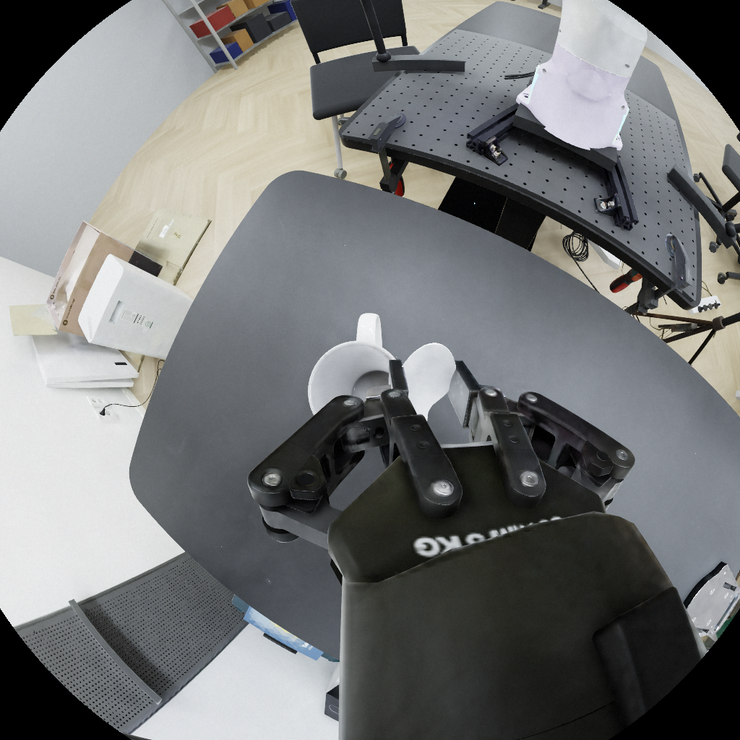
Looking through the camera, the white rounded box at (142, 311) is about 41.0 in away.
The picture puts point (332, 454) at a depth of 4.2 in.
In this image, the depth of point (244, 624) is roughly 24.6 in.
